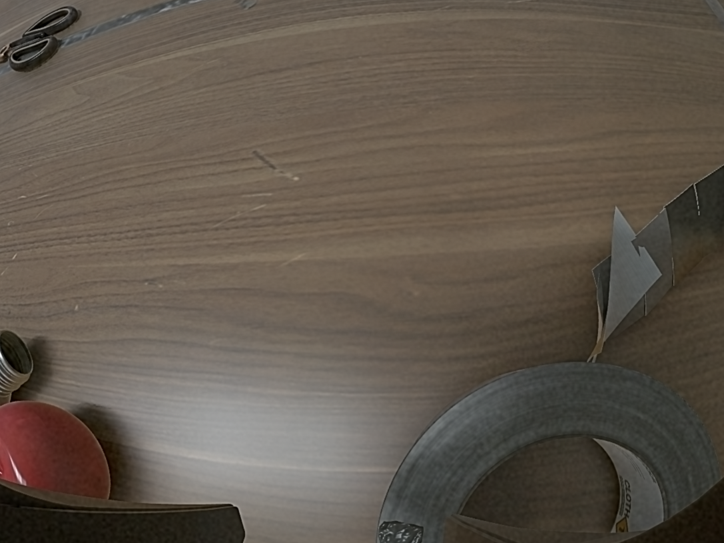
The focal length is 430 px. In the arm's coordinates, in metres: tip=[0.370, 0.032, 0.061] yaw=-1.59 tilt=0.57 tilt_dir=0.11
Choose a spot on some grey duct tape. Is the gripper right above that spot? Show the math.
Grey duct tape: pixel (623, 403)
Spot straight below the gripper: (383, 471)
Offset right in the picture: about 0.091 m
Offset up in the picture: about 0.027 m
Picture right, in the arm's axes = (cos(yaw), sin(yaw)) = (cos(-1.59), sin(-1.59)) = (-0.019, -1.000)
Picture up, in the arm's axes = (-sin(yaw), cos(yaw)) = (1.000, -0.019)
Move = offset right * picture right + offset up * picture up = 0.091 * (-0.019, -1.000) + 0.027 * (1.000, -0.019) = (0.025, -0.092) m
Goal = tip + move = (0.370, 0.032) + (0.025, -0.092) = (0.395, -0.060) m
Length of the move = sqrt(0.025^2 + (-0.092)^2) = 0.095 m
Lined up (within 0.02 m)? 0.095 >= 0.02, so no
